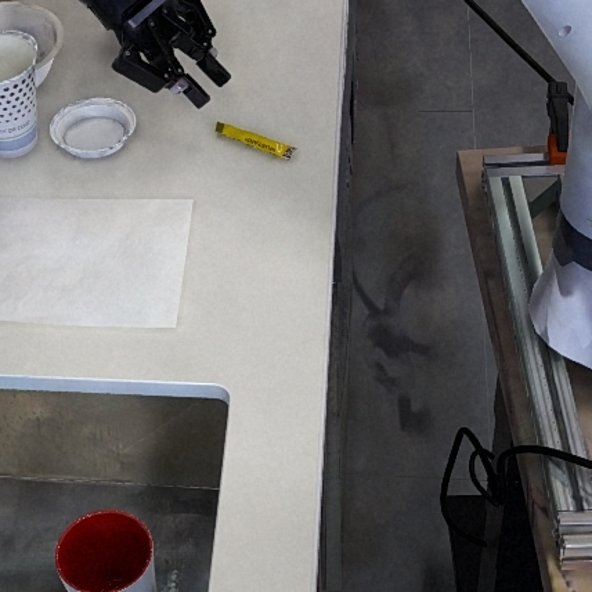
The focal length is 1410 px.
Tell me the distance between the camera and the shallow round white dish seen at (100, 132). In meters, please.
About 1.56m

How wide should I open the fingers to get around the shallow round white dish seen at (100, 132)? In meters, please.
About 0.10m

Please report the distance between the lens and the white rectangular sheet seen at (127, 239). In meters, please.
About 1.44m

